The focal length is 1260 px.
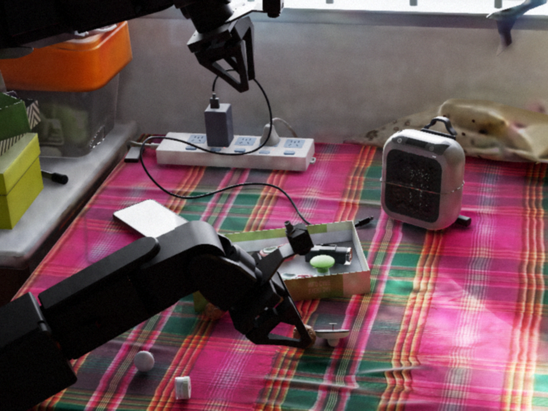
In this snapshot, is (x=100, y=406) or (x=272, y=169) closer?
(x=100, y=406)

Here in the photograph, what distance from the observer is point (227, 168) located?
2158mm

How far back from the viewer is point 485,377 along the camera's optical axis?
1585mm

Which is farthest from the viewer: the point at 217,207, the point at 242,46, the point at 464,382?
the point at 217,207

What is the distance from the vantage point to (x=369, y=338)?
5.501 feet

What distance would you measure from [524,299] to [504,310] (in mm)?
40

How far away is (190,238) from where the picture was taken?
57.20 inches

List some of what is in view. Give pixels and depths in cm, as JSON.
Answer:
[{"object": "white power strip", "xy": [302, 152], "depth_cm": 213.3}, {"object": "charger", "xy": [217, 138], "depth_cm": 215.9}, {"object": "mini heater", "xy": [415, 156], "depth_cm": 188.1}, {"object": "yellow cardboard box", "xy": [10, 210], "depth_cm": 199.7}]

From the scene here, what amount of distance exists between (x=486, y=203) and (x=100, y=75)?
0.68 metres

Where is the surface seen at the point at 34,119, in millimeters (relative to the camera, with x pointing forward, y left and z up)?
(2107, 398, 143)

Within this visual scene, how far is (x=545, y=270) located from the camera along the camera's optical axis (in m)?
1.80

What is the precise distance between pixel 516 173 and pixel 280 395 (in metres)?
0.70

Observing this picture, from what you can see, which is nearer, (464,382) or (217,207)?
(464,382)

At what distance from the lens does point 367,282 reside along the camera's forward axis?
176.7 cm

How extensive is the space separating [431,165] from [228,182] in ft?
1.28

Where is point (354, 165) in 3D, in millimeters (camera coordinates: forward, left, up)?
(2136, -136, 67)

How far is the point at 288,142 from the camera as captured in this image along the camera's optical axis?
217.1 cm

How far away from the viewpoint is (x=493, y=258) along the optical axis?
1.84m
